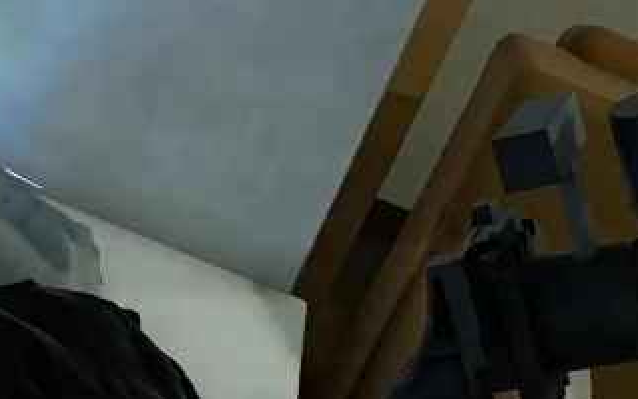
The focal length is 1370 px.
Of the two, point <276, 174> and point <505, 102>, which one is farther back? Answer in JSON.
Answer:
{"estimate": "point <505, 102>"}
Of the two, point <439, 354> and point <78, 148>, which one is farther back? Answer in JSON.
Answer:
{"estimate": "point <78, 148>"}
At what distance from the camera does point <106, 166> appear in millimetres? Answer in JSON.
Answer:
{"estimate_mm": 1192}
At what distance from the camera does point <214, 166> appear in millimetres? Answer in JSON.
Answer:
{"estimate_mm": 1188}
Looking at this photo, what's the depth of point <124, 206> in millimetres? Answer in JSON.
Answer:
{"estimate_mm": 1206}
